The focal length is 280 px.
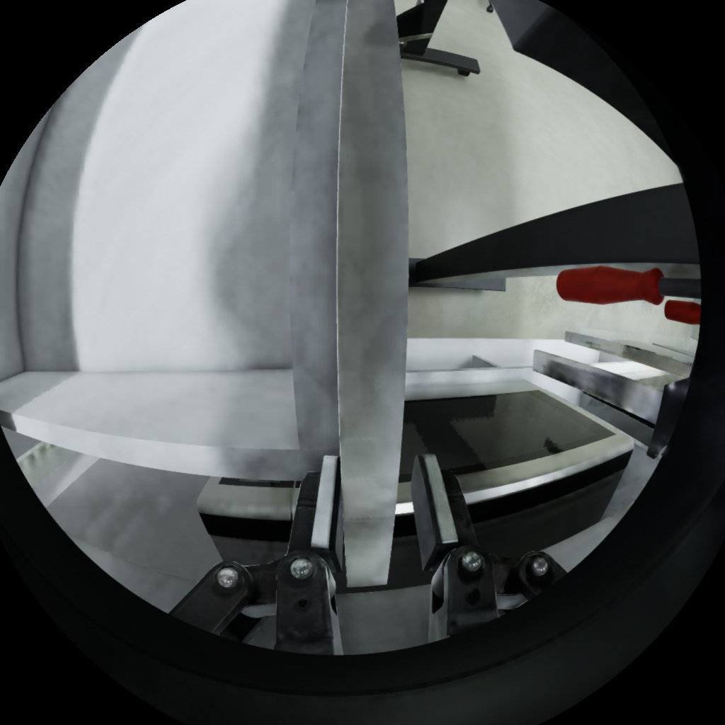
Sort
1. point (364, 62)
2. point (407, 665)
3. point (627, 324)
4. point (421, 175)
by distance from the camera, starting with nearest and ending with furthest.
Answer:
point (407, 665) < point (364, 62) < point (421, 175) < point (627, 324)

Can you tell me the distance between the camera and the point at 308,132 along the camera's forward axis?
0.075 meters

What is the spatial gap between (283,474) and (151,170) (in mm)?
282

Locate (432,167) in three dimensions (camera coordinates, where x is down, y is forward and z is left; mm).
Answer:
(-711, 817, -254)

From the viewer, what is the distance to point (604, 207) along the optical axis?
0.154 metres

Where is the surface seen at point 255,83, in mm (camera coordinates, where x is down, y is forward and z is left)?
(-258, 149, 99)

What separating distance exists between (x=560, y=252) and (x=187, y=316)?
1.212 ft

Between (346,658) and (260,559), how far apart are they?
28.1cm

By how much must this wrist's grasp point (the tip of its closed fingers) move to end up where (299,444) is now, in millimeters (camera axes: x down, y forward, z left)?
(-8, 6, 31)

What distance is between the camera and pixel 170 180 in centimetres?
16.7

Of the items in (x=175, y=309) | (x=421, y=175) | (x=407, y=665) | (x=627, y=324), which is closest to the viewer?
(x=407, y=665)

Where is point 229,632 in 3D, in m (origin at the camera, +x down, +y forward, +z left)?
(0.072, 0.042, 0.036)

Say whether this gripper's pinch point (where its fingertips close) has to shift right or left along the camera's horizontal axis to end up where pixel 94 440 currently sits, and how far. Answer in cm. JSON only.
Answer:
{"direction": "left", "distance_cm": 14.9}

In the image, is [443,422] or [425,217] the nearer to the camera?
[443,422]

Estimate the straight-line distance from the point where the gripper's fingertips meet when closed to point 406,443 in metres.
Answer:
0.209

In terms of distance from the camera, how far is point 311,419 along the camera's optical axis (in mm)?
101

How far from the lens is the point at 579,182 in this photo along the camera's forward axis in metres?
0.852

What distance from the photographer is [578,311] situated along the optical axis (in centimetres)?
100.7

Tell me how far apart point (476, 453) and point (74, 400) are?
0.371 m

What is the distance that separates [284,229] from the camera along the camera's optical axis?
19.2 centimetres

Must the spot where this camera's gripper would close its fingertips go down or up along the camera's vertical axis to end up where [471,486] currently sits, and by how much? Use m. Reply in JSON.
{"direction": "down", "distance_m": 0.070}

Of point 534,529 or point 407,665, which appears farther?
point 534,529

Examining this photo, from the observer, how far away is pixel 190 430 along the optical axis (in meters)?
0.111

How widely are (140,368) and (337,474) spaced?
237 mm

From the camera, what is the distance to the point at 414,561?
0.735 feet

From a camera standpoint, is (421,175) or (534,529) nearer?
(534,529)

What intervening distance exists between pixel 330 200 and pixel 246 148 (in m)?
0.173
